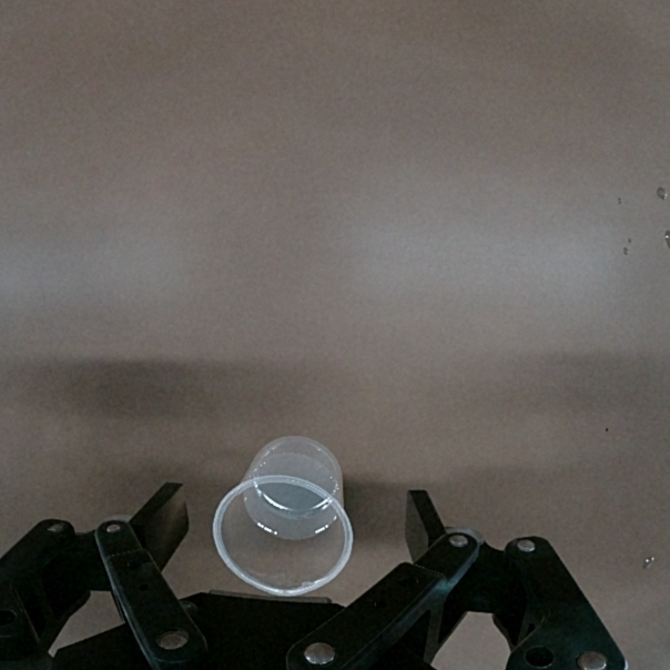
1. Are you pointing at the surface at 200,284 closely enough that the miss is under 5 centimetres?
No
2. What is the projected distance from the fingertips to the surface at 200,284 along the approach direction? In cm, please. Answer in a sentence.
In the gripper's forward direction, the gap from the tips to the surface at 200,284 measures 3 centimetres.
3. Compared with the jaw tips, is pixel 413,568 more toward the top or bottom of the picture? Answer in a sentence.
Pixel 413,568 is nearer the bottom of the picture than the jaw tips.
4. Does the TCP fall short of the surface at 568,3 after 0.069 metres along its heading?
No
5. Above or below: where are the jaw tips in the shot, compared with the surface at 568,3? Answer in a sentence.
The jaw tips appear below the surface at 568,3 in the shot.
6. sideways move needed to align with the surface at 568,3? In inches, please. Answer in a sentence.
The lateral shift required before the jaws line up with the surface at 568,3 is 7 inches right.
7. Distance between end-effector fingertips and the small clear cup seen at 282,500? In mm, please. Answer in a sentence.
The small clear cup seen at 282,500 sits 11 millimetres from the gripper's fingertips.
